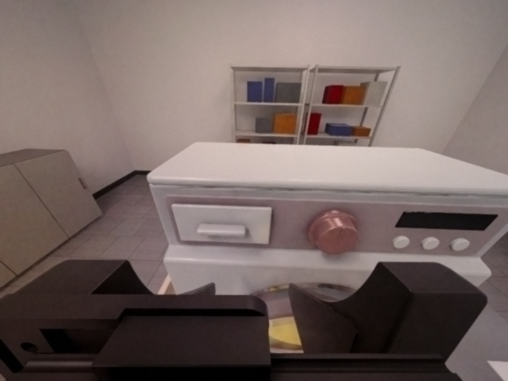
[request] Where does the washing machine soap drawer @ (189, 218) sit laterally compared with the fingertips?
Options: left: 6.5cm | right: 6.5cm
[reply] left: 6.5cm
[request] Where does the washing machine dial @ (337, 229) sit laterally compared with the fingertips?
Options: right: 7.9cm | left: 7.9cm
[reply] right: 7.9cm
[request] Where does pixel (402, 169) sit laterally compared with the fingertips?
Options: left: 16.8cm | right: 16.8cm
[reply] right: 16.8cm
[request] Where does pixel (429, 213) sit laterally compared with the fingertips?
Options: right: 17.4cm | left: 17.4cm
[reply] right: 17.4cm
[request] Where does pixel (346, 296) sit laterally compared with the fingertips?
Options: right: 11.7cm | left: 11.7cm
[reply] right: 11.7cm
[request] With 7.3cm more along my pointing direction, would I still be short of the washing machine soap drawer @ (189, 218)?
Options: Yes | No
[reply] No
[request] Does the TCP fall short of pixel (429, 213) after 9cm along its heading?
Options: No | Yes
[reply] No
